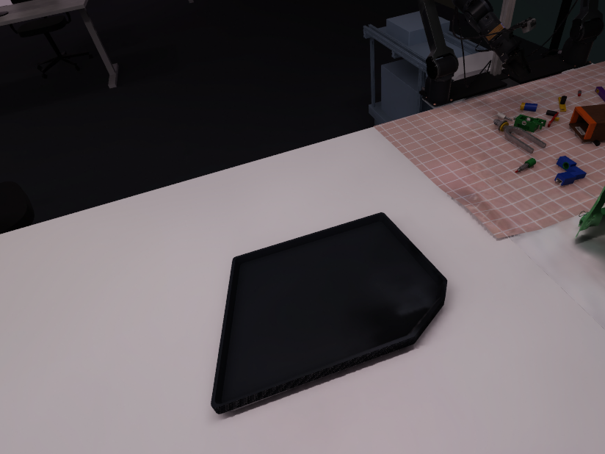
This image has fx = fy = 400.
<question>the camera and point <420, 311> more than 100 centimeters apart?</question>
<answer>No</answer>
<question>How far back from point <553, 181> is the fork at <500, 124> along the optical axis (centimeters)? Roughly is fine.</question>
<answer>Roughly 19 centimeters</answer>
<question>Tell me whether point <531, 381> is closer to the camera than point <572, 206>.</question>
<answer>Yes</answer>
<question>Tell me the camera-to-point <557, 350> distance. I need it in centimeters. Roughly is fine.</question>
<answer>Roughly 72 centimeters</answer>
